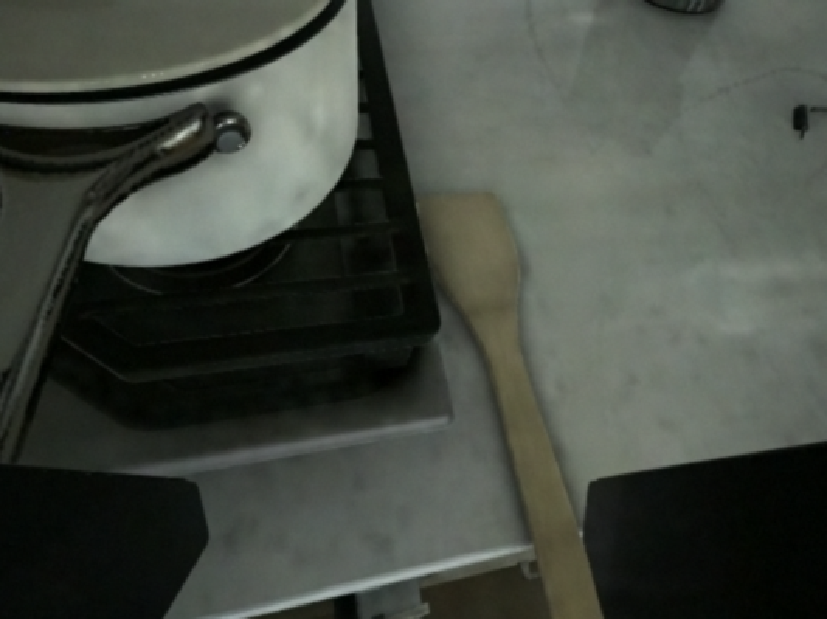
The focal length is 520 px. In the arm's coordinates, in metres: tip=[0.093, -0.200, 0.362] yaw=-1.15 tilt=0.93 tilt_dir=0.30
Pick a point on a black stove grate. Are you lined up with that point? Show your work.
Black stove grate: pixel (259, 346)
Spot straight below the gripper: (378, 599)
Error right in the picture ~ -0.066 m
Error up in the picture ~ 0.097 m
Picture right, in the arm's axes = (cos(yaw), sin(yaw)) = (cos(-1.15), sin(-1.15)) = (0.408, -0.913)
Picture up, in the arm's axes = (-sin(yaw), cos(yaw)) = (0.913, 0.408)
Move = error right * picture right + error up * picture up = -0.066 * (0.408, -0.913) + 0.097 * (0.913, 0.408) = (0.062, 0.100) m
New position = tip + move = (0.093, -0.200) + (0.062, 0.100) = (0.155, -0.100) m
Length of the move = sqrt(0.062**2 + 0.100**2) = 0.118 m
Lined up (within 0.02 m)? 0.118 >= 0.02, so no
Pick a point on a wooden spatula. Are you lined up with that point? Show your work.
Wooden spatula: pixel (469, 235)
Spot straight below the gripper: (378, 599)
Error right in the picture ~ 0.042 m
Error up in the picture ~ 0.212 m
Picture right, in the arm's axes = (cos(yaw), sin(yaw)) = (cos(-1.15), sin(-1.15)) = (0.408, -0.913)
Picture up, in the arm's axes = (-sin(yaw), cos(yaw)) = (0.913, 0.408)
Move = error right * picture right + error up * picture up = 0.042 * (0.408, -0.913) + 0.212 * (0.913, 0.408) = (0.211, 0.048) m
New position = tip + move = (0.093, -0.200) + (0.211, 0.048) = (0.304, -0.152) m
Length of the move = sqrt(0.211**2 + 0.048**2) = 0.216 m
Lined up (within 0.02 m)? 0.216 >= 0.02, so no
